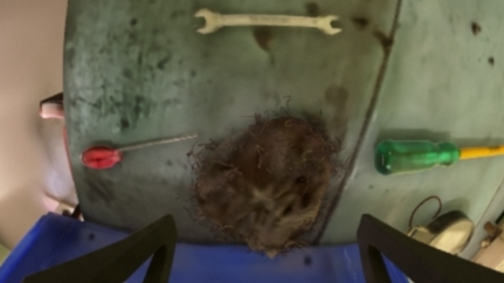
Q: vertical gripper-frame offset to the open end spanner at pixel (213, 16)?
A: 9.5 cm up
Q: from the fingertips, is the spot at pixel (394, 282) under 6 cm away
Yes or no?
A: no
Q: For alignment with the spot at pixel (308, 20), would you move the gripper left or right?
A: right
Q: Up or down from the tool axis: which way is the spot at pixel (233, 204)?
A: down
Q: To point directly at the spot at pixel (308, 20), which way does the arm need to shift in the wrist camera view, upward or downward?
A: up
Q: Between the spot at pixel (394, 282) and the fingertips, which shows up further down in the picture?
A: the spot at pixel (394, 282)
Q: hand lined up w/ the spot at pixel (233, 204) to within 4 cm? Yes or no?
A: yes
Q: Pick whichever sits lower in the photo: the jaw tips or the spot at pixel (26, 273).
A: the spot at pixel (26, 273)
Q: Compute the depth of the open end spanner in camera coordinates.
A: 13.2 cm
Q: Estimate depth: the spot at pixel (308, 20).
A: 13.5 cm
